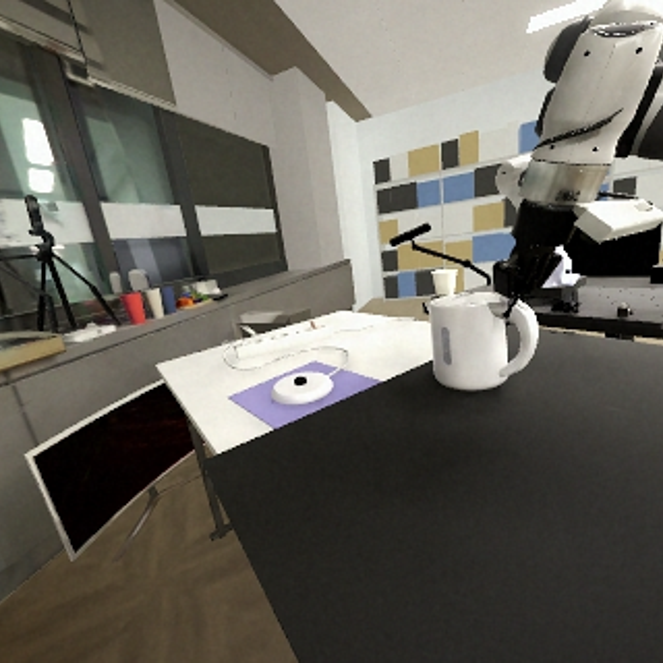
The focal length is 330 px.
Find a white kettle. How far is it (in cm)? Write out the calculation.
Location: (481, 361)
Edges: (478, 292), (490, 387)
Size in pixels = sqrt((490 - 478)**2 + (387 - 292)**2) = 96 px
Real size ~ 16.9 cm
Distance from the camera = focal length * real size / size in pixels = 330 * 16.9 / 96 = 58.1 cm
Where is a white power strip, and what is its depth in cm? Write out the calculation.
Location: (301, 334)
Edges: (236, 351), (333, 327)
Size in pixels = sqrt((333 - 236)**2 + (351 - 327)**2) = 100 px
Real size ~ 32.0 cm
Distance from the camera = focal length * real size / size in pixels = 330 * 32.0 / 100 = 105.6 cm
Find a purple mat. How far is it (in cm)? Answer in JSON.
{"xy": [268, 409], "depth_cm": 65.8}
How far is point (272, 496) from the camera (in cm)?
40.9
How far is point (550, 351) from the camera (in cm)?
72.1
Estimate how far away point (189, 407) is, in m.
0.726
